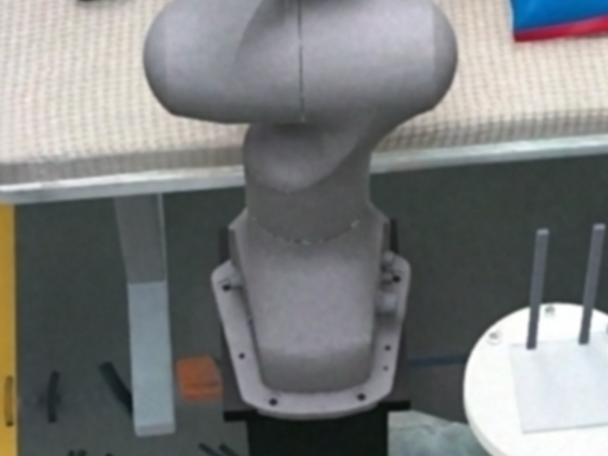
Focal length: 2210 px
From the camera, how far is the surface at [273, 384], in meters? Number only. 2.03
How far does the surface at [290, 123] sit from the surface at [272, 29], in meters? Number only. 0.15
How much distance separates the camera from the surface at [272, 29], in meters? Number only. 1.78
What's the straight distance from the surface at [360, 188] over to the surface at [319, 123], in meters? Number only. 0.12
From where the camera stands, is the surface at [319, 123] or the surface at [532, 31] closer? surface at [319, 123]
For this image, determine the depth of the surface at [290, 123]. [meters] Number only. 1.91
